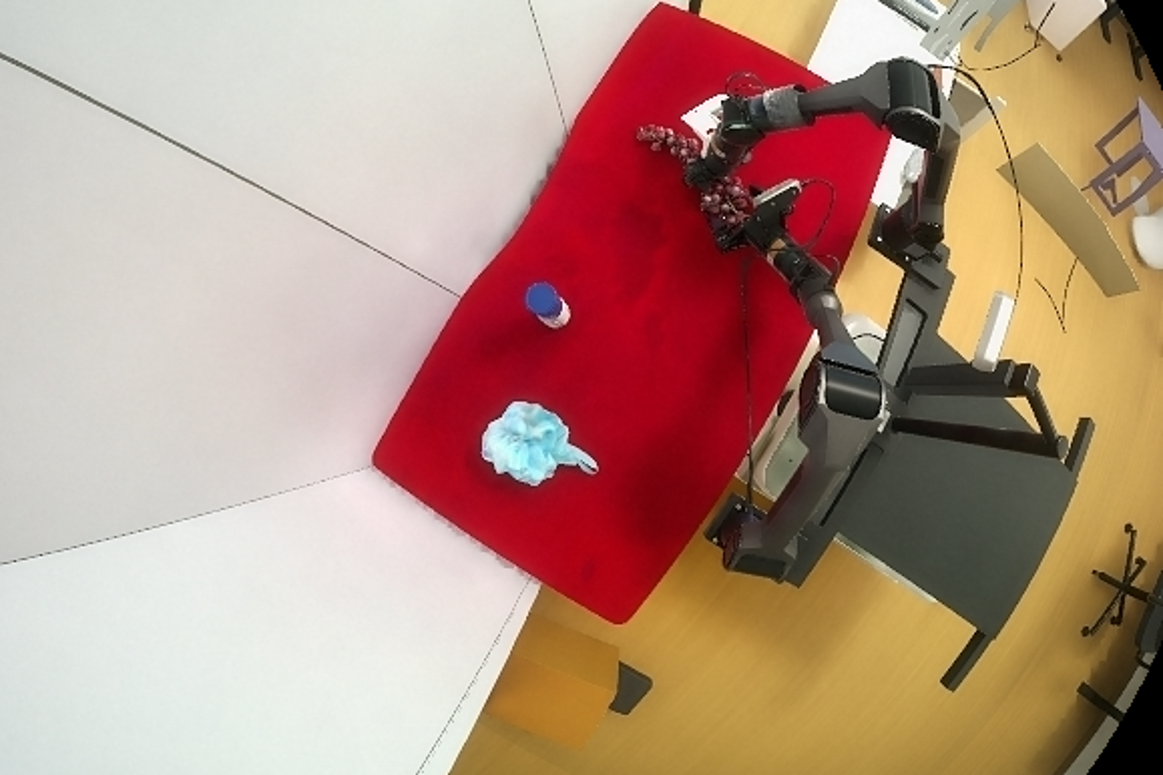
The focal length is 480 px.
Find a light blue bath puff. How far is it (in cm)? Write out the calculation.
Pixel: (539, 440)
Opposite edges: (512, 475), (566, 427)
Size in pixels = sqrt((566 - 512)**2 + (475 - 427)**2) = 72 px
Physical size ~ 11.8 cm
Depth = focal length * physical size / size in pixels = 480 * 11.8 / 72 = 78.7 cm
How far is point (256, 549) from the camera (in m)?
0.531
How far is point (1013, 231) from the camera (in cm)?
121.9
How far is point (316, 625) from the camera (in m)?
0.476
